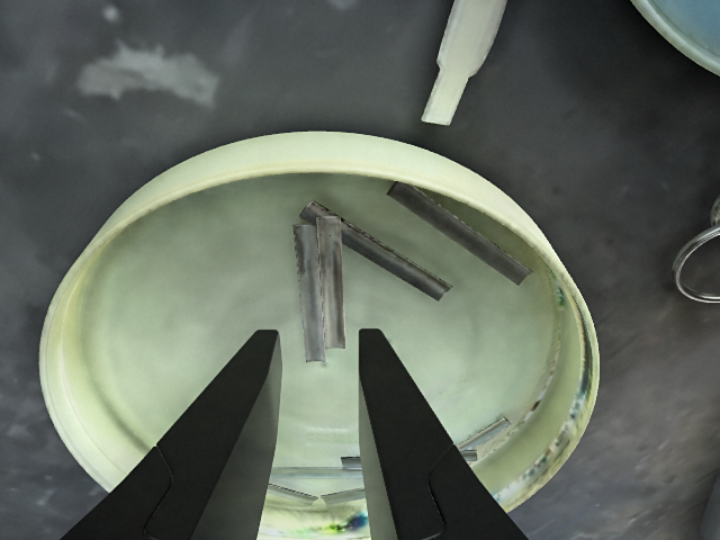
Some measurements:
(1) the camera and the grey strips near (477, 440) more than 91mm apart?
Solution: Yes.
(2) The strip near (312, 474) and the thin silver ring near (681, 286): which of them is farther from the lens?
Solution: strip
(3) Along the viewing direction, how far away is pixel (279, 329)? Report lengths in mm.
Solution: 131
(4) Is the separation between pixel (350, 356) and the camera under 280mm?
Solution: Yes.
(5) What distance separates pixel (430, 532) from the camera? Report lengths in mm.
Solution: 73
(6) the depth at pixel (489, 539)? Report lengths in mm.
Solution: 72
